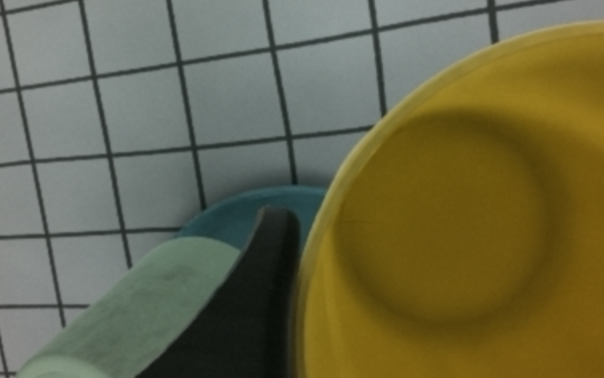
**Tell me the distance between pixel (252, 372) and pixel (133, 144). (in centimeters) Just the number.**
29.1

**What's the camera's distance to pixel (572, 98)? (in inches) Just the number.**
5.0

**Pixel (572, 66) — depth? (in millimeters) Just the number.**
106

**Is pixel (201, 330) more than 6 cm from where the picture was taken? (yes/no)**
yes

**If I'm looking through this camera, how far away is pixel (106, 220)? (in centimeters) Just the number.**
35.8

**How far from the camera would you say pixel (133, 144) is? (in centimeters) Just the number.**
34.4

